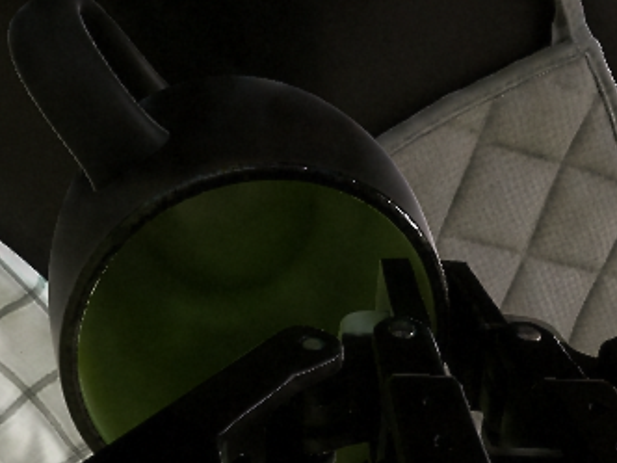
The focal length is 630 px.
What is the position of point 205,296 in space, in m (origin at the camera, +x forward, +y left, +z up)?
(0.238, 0.039, -0.024)

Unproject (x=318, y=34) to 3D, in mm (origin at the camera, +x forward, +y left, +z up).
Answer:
(288, -5, 90)

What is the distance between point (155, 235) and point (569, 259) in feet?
0.777

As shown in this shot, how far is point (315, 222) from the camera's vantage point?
24.0 centimetres

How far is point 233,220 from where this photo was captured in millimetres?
232

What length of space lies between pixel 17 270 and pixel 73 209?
162 millimetres

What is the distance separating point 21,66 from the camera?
0.429 feet

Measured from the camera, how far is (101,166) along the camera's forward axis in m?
0.134

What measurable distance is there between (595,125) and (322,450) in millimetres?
268

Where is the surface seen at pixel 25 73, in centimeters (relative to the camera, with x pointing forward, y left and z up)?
(13.0, 5.9, 3.3)

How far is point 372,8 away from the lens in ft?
0.950

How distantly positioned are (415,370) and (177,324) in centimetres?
13.1

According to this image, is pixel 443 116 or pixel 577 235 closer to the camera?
pixel 443 116

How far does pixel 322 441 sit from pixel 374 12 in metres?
0.222

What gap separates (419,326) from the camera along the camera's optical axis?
12.7cm

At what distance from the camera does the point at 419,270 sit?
6.61 inches

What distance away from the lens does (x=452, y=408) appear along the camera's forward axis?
0.096 metres

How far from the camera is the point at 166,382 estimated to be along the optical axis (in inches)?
7.89

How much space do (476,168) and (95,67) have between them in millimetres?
232
